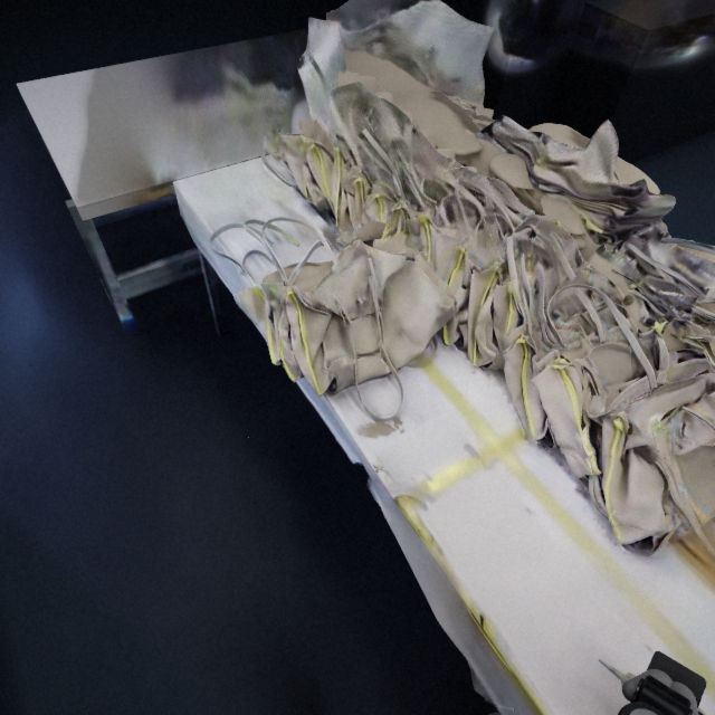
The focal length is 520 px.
Let me know the depth of point 379,249. Around 1.31 m.
Camera distance of point 695,246? Around 1.33 m.
between point 608,153 and point 287,125 which is further from camera Point 287,125.
Let me know the depth of point 496,161. Around 1.57 m.
Need depth of point 374,232 from the camera. Around 1.48 m.
Estimate the distance that separates point 287,125 and point 496,161. Around 0.80 m.
i need the depth for point 460,272 Around 1.31 m.
How far is it from point 460,272 over to point 608,153? Around 0.58 m.
